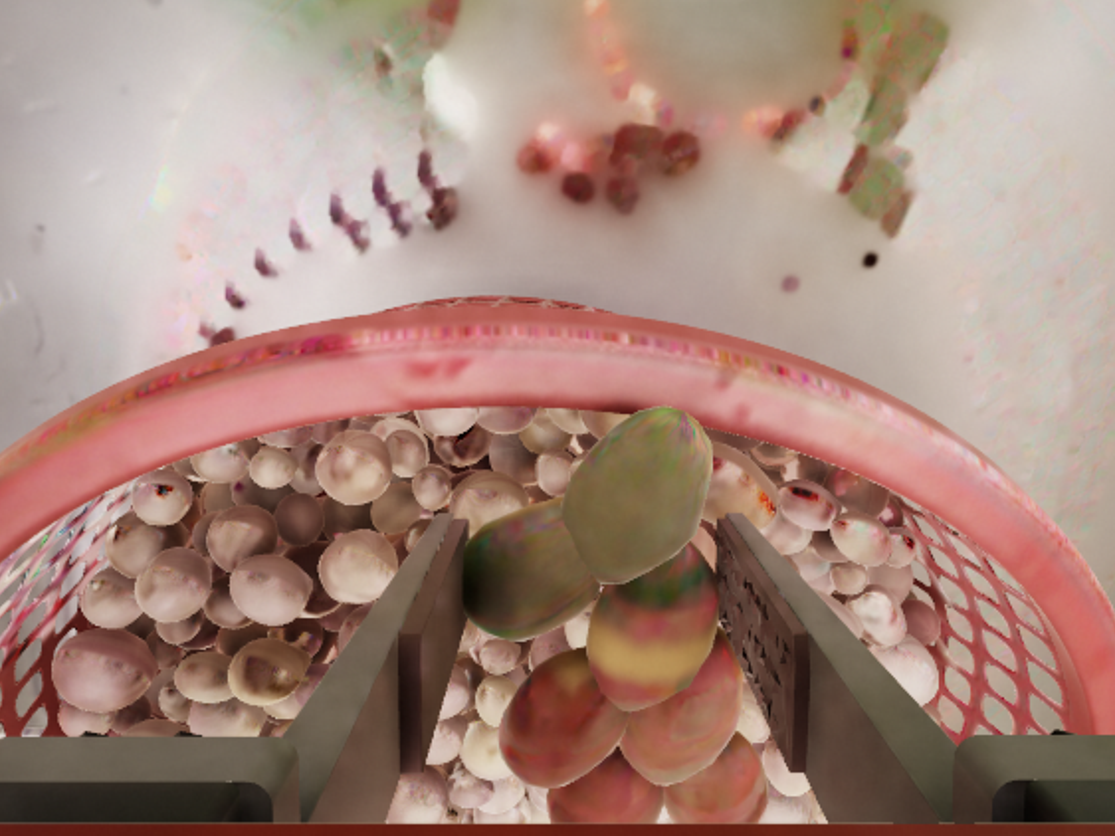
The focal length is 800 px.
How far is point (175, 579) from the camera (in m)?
0.238
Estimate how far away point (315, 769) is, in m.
0.076
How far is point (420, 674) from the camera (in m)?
0.106
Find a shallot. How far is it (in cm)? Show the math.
Position in the image: (270, 589)
Edges: (233, 571), (304, 606)
Size in pixels = √((304 - 233)² + (606 - 571)²) = 79 px
Real size ≈ 2.3 cm
Distance = focal length · real size / size in pixels = 800 · 2.3 / 79 = 23.3 cm
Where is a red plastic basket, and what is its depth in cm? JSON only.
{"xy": [266, 385], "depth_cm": 16.2}
